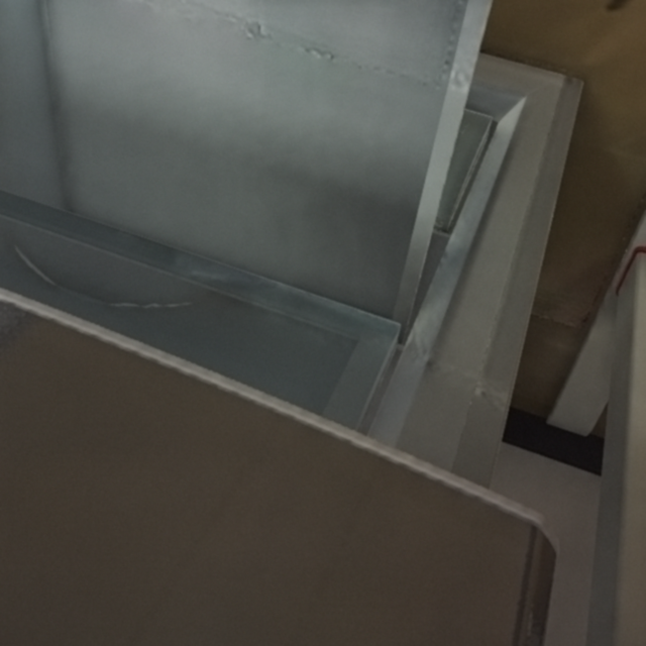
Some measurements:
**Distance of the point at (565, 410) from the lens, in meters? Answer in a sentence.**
The point at (565, 410) sits 1.028 meters from the camera.

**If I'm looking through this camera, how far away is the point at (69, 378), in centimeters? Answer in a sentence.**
Seen from the camera, the point at (69, 378) lies at a depth of 25.9 centimeters.

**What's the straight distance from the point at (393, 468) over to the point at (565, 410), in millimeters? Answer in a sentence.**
The 3D distance between the point at (393, 468) and the point at (565, 410) comes to 839 millimeters.

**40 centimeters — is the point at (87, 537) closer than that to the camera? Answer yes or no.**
yes

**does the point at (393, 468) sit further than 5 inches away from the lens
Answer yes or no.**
yes

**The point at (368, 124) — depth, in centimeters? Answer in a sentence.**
The camera sees the point at (368, 124) at a depth of 53.9 centimeters.

